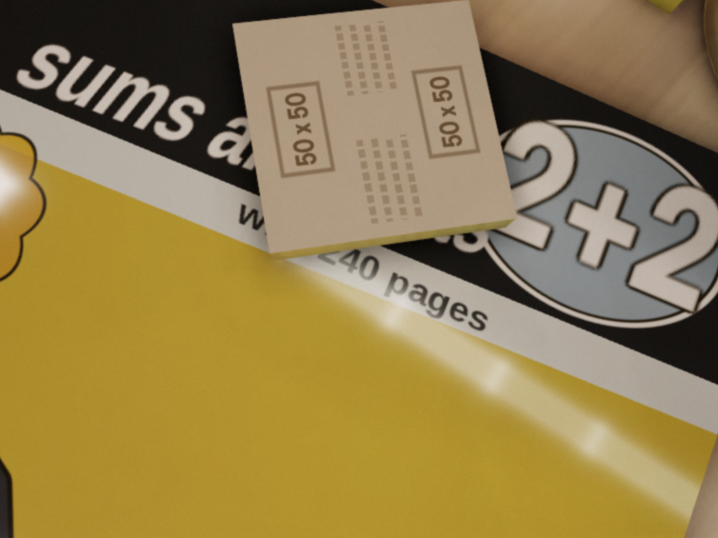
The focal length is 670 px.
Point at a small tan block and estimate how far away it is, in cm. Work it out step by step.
Location: (353, 123)
Edges: (251, 142), (492, 107)
Apparent size = sqrt((492 - 251)**2 + (142 - 107)**2) = 244 px
Physical size ~ 5.0 cm
Distance = focal length * physical size / apparent size = 670 * 5.0 / 244 = 13.7 cm
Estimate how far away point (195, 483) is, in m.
0.14
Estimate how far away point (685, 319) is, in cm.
15.4
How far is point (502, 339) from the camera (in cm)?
14.8
